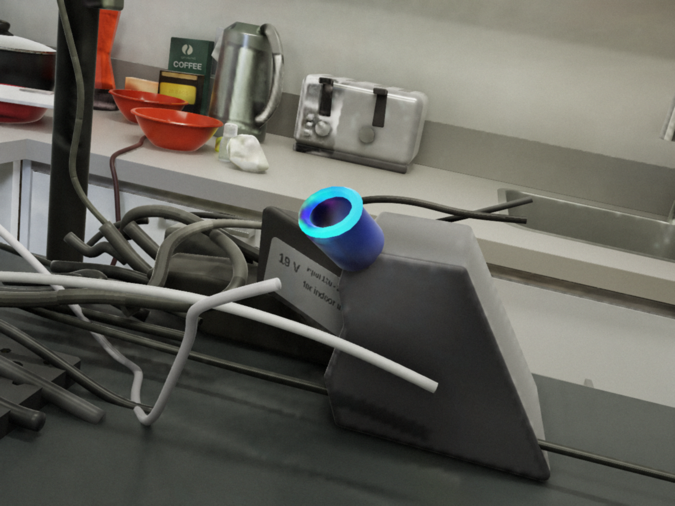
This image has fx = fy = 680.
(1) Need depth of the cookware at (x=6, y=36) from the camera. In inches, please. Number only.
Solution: 58.6
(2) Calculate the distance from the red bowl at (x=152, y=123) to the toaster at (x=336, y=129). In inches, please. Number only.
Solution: 16.1
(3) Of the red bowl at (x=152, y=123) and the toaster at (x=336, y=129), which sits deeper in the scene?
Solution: toaster
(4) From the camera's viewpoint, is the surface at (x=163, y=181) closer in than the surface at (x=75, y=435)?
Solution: Nope
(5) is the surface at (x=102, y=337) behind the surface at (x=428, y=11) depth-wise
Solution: Nope
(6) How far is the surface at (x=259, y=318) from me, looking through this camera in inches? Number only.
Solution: 12.5
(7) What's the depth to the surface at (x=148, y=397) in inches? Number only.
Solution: 14.5
